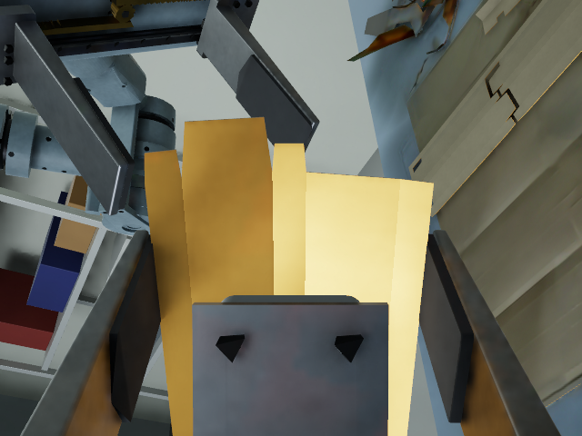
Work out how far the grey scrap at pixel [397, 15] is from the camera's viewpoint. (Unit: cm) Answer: 83.9 centimetres.
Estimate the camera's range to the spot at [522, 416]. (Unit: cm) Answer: 13.0 centimetres.
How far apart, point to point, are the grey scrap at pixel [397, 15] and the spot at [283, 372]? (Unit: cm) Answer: 81.1 centimetres.
